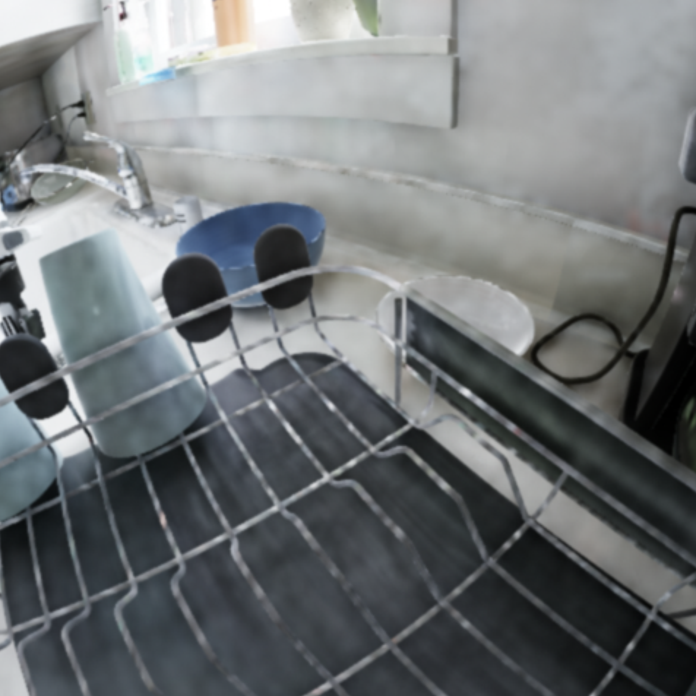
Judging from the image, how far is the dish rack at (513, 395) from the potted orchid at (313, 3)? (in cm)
~45.9 cm.
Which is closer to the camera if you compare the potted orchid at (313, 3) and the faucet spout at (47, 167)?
The potted orchid.
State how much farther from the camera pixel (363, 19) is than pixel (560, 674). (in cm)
~19.6 cm.
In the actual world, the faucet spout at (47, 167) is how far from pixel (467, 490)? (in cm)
~82.5 cm.
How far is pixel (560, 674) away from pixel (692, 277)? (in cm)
~24.6 cm.
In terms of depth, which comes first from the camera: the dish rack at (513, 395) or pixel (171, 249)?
The dish rack at (513, 395).
